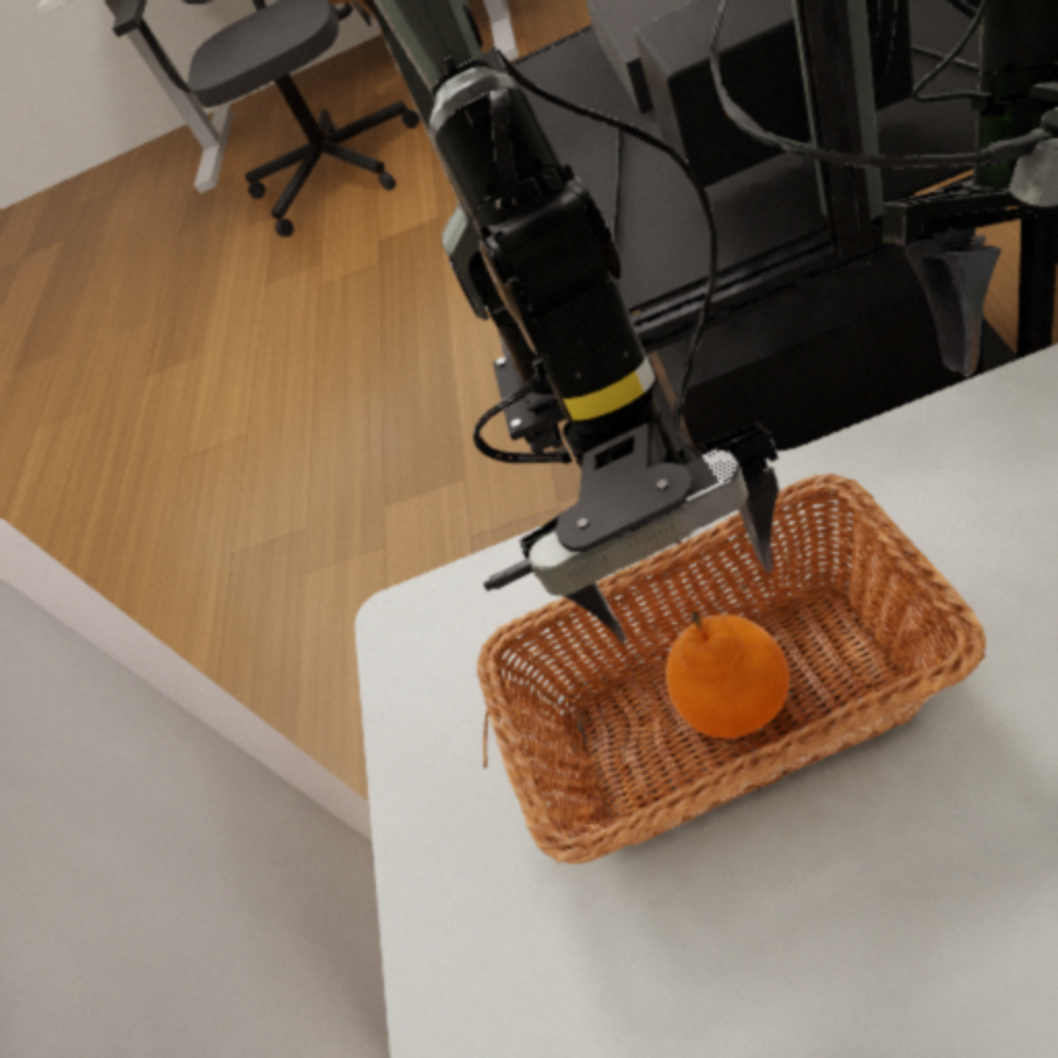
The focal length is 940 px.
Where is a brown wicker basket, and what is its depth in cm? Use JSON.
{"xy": [879, 709], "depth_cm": 54.3}
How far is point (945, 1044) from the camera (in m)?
0.518
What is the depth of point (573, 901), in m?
0.638
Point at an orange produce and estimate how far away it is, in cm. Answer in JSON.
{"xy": [734, 664], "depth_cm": 61.2}
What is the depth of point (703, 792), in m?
0.551
